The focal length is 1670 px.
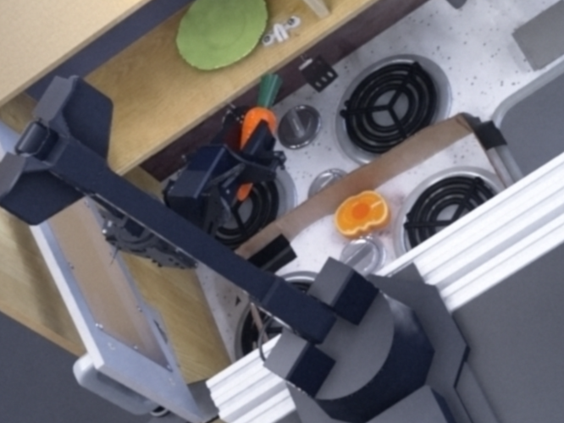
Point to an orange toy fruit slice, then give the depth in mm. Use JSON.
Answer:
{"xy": [350, 226], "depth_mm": 1749}

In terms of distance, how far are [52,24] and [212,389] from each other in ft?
1.18

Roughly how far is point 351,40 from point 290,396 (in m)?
0.56

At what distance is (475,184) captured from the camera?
1.70 meters

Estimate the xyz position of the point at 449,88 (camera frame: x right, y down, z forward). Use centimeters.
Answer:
(17.8, -13.1, 177.8)

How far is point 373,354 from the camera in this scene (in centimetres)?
130.0

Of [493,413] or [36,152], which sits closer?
[36,152]

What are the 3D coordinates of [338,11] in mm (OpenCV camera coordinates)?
(53, -190, 1578)

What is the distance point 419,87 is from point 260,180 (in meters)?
0.35

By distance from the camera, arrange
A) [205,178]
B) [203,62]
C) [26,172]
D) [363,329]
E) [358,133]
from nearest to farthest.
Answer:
1. [26,172]
2. [363,329]
3. [205,178]
4. [203,62]
5. [358,133]

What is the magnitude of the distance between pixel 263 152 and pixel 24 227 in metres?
0.22

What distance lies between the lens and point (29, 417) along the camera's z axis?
269.3 centimetres

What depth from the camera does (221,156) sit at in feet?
4.84

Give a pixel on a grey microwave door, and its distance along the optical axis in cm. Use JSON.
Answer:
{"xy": [110, 362], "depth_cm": 134.8}

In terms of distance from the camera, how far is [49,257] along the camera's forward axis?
1.41 meters

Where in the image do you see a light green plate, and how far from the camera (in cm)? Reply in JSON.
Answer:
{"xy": [222, 14], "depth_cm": 164.7}

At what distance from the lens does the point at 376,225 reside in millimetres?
1737

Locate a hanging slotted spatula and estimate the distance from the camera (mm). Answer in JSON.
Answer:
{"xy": [308, 71], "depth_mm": 1794}

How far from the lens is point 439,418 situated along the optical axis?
1.29 m

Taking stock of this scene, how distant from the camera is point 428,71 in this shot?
1800 millimetres

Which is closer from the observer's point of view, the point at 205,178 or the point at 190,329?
the point at 205,178
